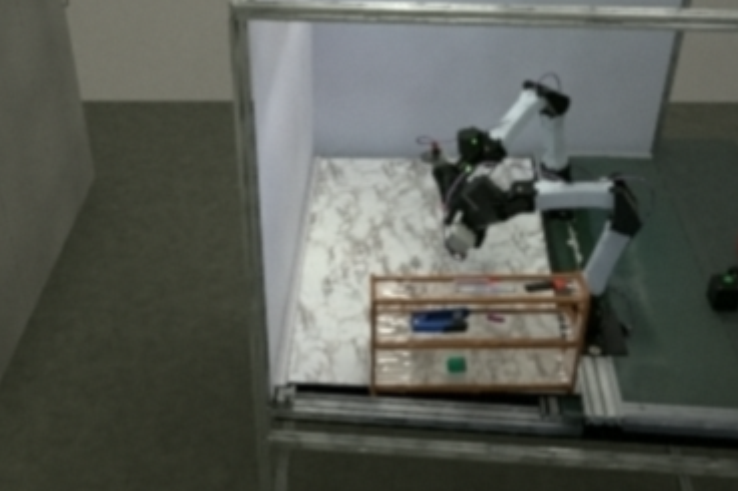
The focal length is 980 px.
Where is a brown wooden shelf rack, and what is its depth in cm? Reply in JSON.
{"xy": [546, 337], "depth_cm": 230.3}
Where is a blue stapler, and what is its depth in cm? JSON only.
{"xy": [426, 325], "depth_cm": 230.7}
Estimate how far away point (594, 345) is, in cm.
249.1
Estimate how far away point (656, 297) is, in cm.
266.4
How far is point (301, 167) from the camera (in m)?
2.953
